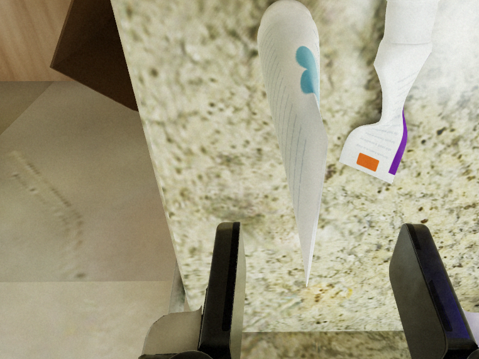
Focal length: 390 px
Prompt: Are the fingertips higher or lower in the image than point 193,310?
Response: higher

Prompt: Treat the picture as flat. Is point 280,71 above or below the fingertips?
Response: above

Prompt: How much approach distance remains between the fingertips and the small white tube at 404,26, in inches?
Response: 6.7 in

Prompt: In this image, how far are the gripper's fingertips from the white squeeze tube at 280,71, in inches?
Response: 3.4 in

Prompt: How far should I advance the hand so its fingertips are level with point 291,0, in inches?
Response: 7.8 in

